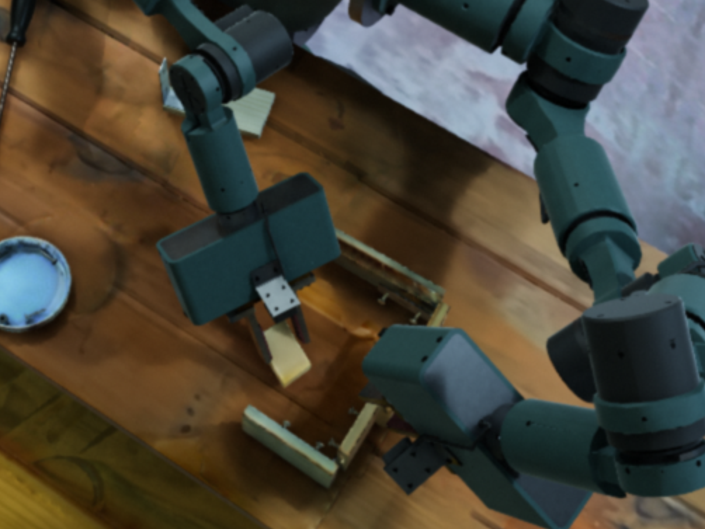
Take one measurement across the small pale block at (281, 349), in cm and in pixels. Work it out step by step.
True span ≈ 5.4 cm
Edges: (269, 328), (297, 377)
Span in pixels = √((297 - 269)² + (377 - 328)²) = 56 px
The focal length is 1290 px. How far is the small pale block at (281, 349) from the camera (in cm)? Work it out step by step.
Distance from the camera = focal length · true span / span in pixels = 1290 · 5.4 / 56 = 124.4 cm
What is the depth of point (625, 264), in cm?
103.4
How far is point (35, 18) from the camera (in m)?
1.432
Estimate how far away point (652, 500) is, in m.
1.191
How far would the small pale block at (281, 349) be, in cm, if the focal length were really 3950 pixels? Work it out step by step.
Distance from the camera = focal length · true span / span in pixels = 3950 · 5.4 / 56 = 380.9 cm
